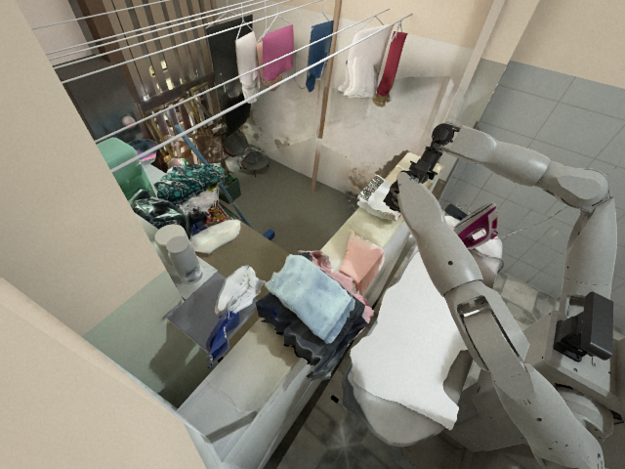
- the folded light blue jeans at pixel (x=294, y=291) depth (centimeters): 67.8
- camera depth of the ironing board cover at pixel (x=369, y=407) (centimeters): 98.4
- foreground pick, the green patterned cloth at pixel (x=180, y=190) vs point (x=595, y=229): point (x=595, y=229)
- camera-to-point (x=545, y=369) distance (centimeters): 78.5
